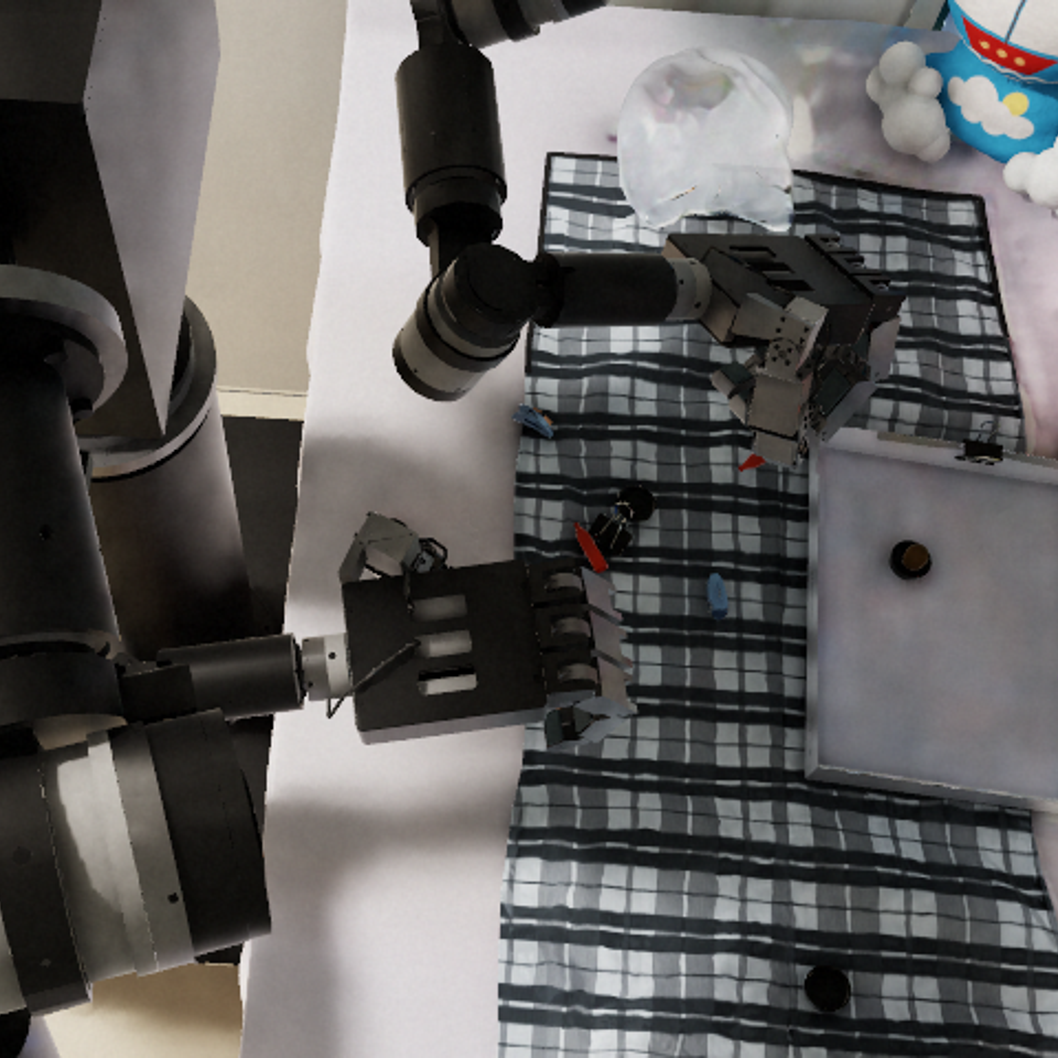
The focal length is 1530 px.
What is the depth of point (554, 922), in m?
1.112
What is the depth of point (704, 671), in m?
1.198
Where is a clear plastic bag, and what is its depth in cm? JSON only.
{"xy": [691, 148], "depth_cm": 139.0}
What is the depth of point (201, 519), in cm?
118.4
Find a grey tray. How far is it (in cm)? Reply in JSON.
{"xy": [988, 629], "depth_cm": 122.8}
